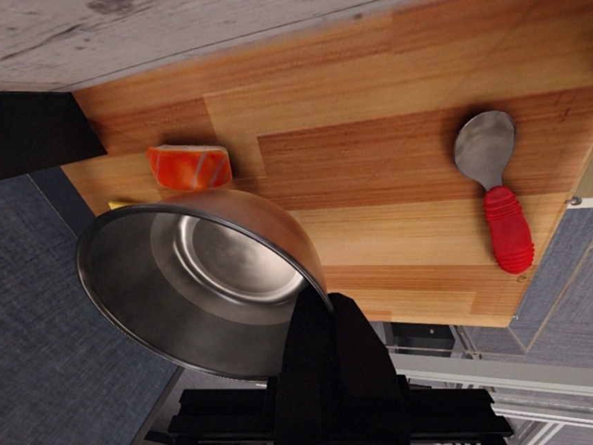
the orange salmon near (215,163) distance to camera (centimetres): 14.8
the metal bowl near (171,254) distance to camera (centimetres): 13.9
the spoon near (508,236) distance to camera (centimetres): 13.5
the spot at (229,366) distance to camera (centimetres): 13.1
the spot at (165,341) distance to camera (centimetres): 12.8
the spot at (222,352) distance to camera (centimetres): 13.7
